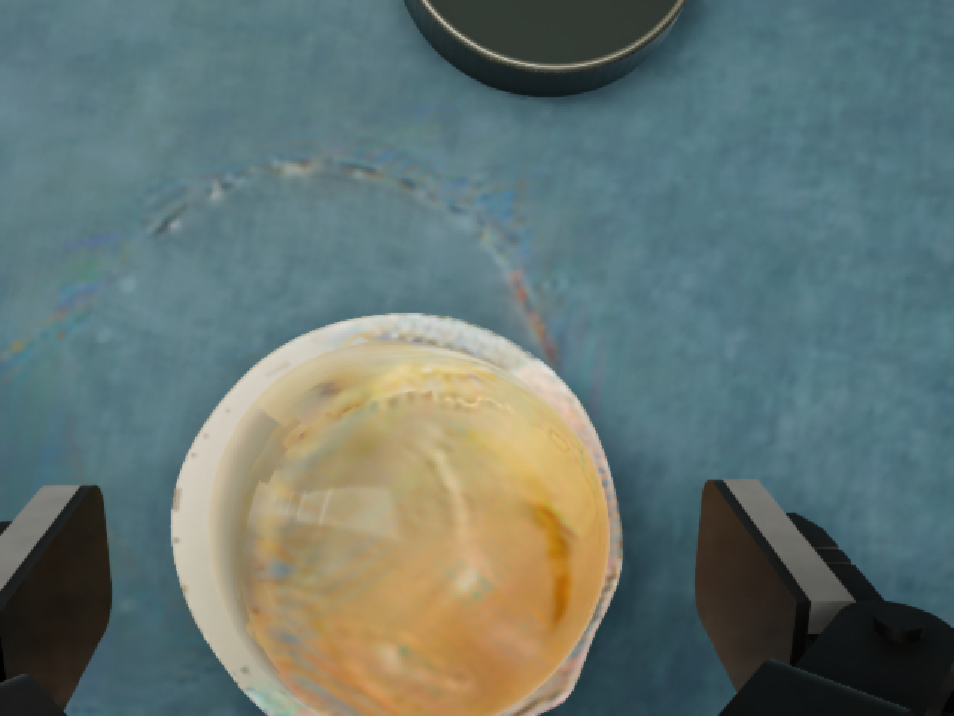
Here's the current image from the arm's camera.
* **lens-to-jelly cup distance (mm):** 165
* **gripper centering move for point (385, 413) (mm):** left by 4, up by 11
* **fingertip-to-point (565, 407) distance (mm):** 74
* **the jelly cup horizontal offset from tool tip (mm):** right by 6
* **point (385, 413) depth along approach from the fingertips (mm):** 17
